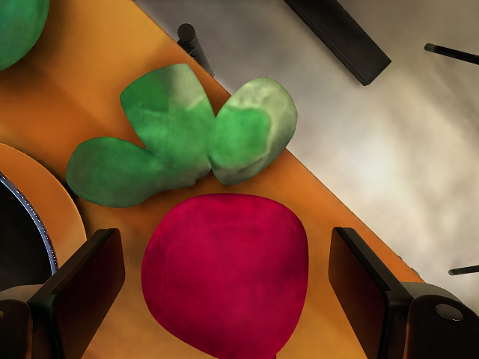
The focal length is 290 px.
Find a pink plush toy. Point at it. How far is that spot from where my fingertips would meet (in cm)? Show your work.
Where the fingertips would meet: at (228, 244), depth: about 10.9 cm
Pink plush toy: at (219, 249), depth: about 9.3 cm
Ahead = object depth - fingertip depth = 9.3 - 10.9 = -1.6 cm
Right of the fingertips: about -0.2 cm
Down from the fingertips: about -0.2 cm
Distance = sqrt(ahead^2 + right^2 + down^2) = sqrt((-1.6)^2 + (-0.2)^2 + (-0.2)^2) = 1.6 cm
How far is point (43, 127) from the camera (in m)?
0.123
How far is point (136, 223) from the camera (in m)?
0.130
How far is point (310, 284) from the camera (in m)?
0.136
